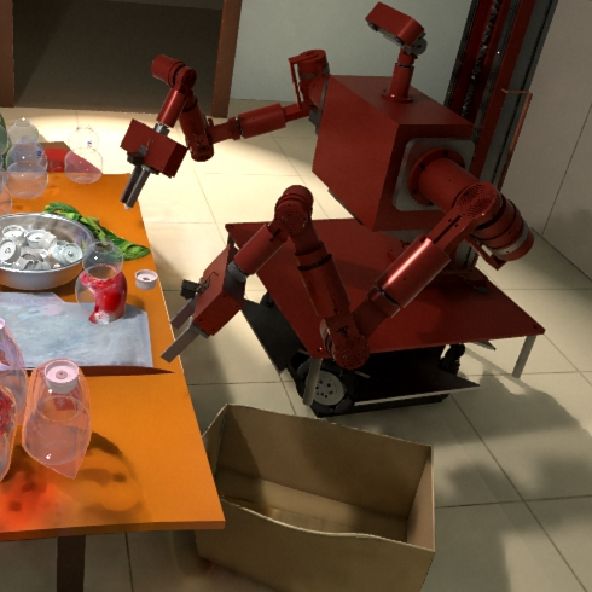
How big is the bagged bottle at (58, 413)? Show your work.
Actual span ≈ 16.7 cm
Edge pixels: (51, 468), (67, 358)
Span in the image = √((67 - 51)² + (468 - 358)²) = 111 px
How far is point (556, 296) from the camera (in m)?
2.387
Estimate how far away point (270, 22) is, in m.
3.276
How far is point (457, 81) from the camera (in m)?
1.644
